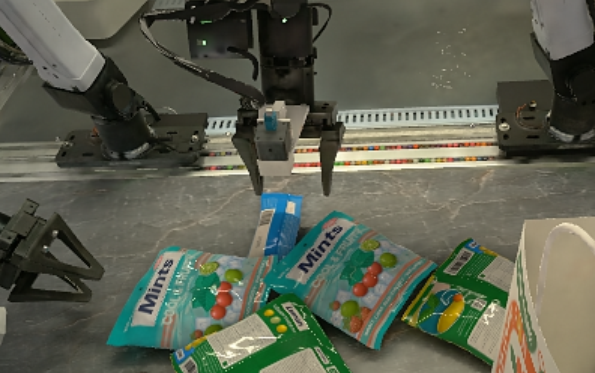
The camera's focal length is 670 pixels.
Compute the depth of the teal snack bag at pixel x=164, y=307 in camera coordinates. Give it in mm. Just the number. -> 730
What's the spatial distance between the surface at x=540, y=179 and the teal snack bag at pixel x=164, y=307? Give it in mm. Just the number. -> 483
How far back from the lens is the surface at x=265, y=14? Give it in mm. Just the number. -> 702
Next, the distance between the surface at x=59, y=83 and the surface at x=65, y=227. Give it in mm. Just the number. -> 204
